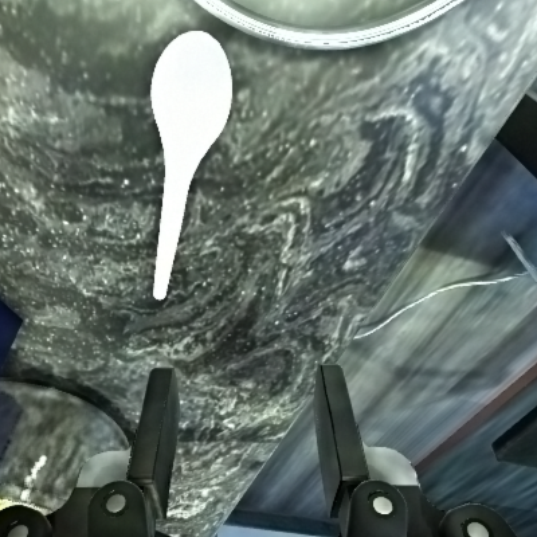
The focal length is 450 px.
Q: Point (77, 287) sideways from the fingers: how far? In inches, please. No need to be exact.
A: Just about 4 inches left.
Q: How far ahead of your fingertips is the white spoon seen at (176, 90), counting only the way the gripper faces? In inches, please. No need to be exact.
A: 5 inches.
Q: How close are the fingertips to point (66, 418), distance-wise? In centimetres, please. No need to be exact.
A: About 22 centimetres.
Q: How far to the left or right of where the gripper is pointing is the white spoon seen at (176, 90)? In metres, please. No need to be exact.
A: 0.03 metres left, approximately.
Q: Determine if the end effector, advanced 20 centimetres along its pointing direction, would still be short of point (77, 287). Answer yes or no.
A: no
